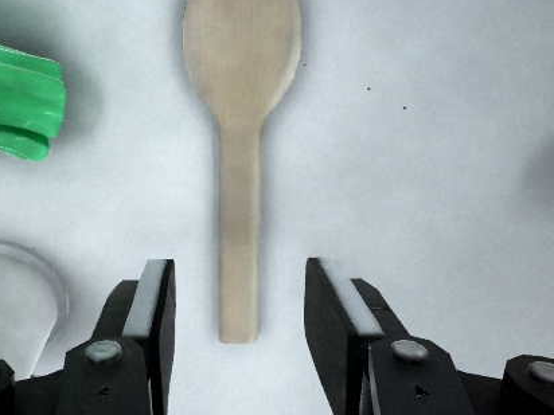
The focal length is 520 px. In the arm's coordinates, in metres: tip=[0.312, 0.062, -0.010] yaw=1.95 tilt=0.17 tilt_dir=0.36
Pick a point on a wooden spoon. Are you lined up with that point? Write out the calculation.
Wooden spoon: pixel (260, 40)
Going straight down, the gripper lands at: (233, 217)
Gap right in the image ~ 0.007 m
Gap up in the image ~ 0.054 m
Image right, in the arm's axes = (cos(yaw), sin(yaw)) = (cos(1.95), sin(1.95)) = (-0.370, 0.929)
Image up, in the arm's axes = (-sin(yaw), cos(yaw)) = (-0.929, -0.370)
Move = gap right * image right + gap up * image up = 0.007 * (-0.370, 0.929) + 0.054 * (-0.929, -0.370) = (-0.053, -0.013) m
Target = tip + move = (0.312, 0.062) + (-0.053, -0.013) = (0.259, 0.049) m
Length of the move = sqrt((-0.053)**2 + (-0.013)**2) = 0.055 m
Lined up (within 0.02 m)? 0.055 >= 0.02, so no
